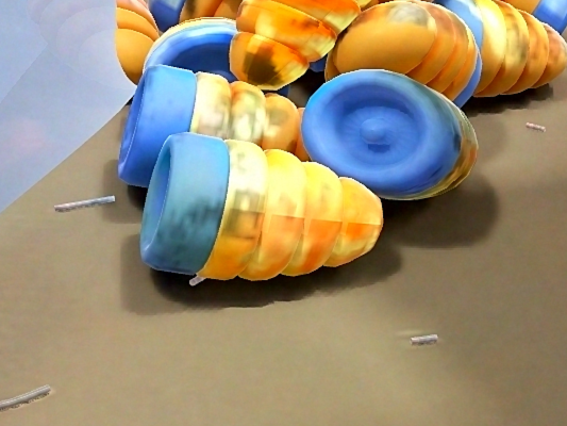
Depth-wise, the surface at column 232, row 302 or the surface at column 499, row 191: which comes first?
the surface at column 232, row 302
Would you say the surface at column 189, row 212 is behind the surface at column 92, row 215, depth-wise, from the camera's view?
no
The surface at column 389, row 129 is how far from the camera? Answer in mm.
~216 mm
Find the depth of the surface at column 187, row 152. Answer in mm.
~198 mm
Range to the surface at column 18, row 387? Answer in mm.
~181 mm
